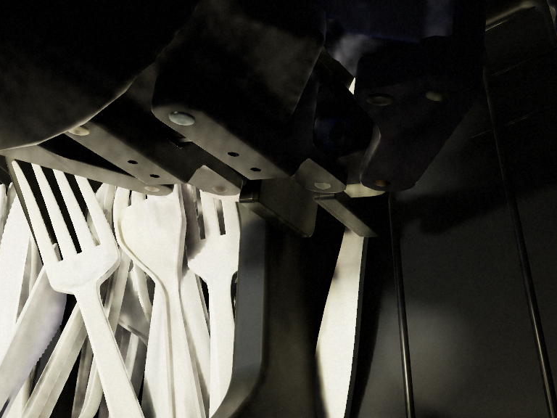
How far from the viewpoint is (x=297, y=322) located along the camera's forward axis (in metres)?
0.233

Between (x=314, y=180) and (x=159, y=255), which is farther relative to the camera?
(x=159, y=255)

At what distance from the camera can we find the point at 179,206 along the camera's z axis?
25.5 centimetres

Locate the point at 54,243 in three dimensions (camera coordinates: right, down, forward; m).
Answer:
(-0.081, 0.012, 0.287)

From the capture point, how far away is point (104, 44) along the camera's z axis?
107 mm

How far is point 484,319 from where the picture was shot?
0.213 m

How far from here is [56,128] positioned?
117mm

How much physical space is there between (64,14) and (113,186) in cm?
18.9

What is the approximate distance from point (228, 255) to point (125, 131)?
95 mm

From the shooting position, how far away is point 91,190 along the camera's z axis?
284 mm

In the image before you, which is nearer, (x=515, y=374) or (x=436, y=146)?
(x=436, y=146)

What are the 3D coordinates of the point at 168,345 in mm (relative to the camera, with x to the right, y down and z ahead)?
(-33, 42, 241)

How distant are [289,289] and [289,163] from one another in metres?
0.075

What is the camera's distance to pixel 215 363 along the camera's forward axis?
226 millimetres

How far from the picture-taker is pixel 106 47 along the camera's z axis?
0.353 feet

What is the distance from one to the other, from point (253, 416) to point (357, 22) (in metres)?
0.110

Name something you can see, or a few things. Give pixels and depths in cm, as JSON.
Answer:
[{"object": "plastic fork", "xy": [80, 268], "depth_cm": 27.3}, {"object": "white plastic utensil", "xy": [338, 329], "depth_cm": 23.0}]

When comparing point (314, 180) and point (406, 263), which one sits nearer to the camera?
point (314, 180)
